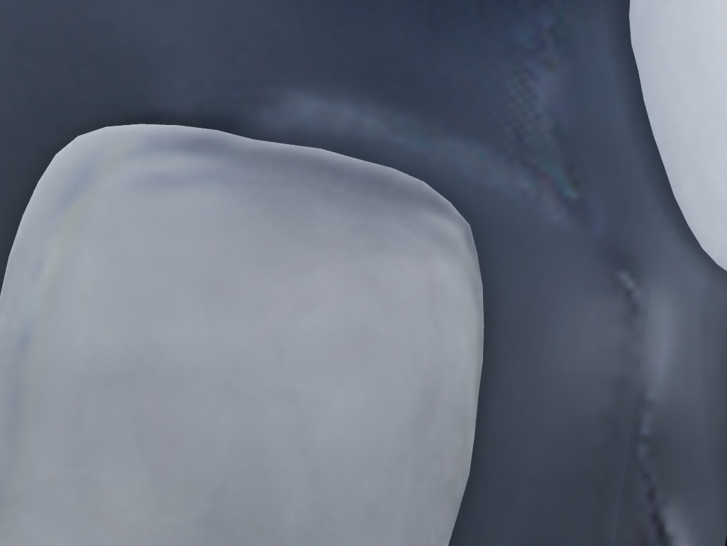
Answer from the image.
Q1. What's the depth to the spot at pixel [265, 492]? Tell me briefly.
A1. Its depth is about 5.8in.

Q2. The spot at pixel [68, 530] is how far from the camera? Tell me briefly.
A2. About 5.8in.

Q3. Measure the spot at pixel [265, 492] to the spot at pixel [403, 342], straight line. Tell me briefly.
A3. About 1.3in.

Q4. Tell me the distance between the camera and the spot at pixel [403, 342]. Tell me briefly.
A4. Maybe 6.1in.

